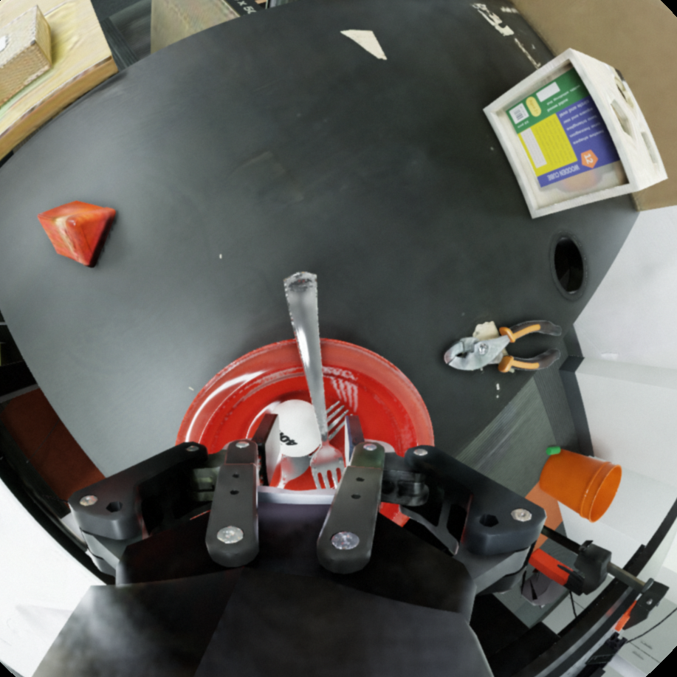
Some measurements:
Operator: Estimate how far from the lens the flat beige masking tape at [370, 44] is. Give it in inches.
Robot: The depth is 9.3 in.
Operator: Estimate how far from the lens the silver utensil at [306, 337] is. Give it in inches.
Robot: The depth is 7.0 in.
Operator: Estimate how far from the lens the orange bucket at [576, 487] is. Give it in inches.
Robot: The depth is 44.3 in.
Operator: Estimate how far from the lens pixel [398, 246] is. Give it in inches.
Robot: The depth is 10.1 in.
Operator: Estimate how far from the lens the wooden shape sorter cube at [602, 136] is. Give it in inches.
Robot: The depth is 7.0 in.
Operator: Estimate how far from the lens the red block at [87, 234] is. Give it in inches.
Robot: The depth is 6.6 in.
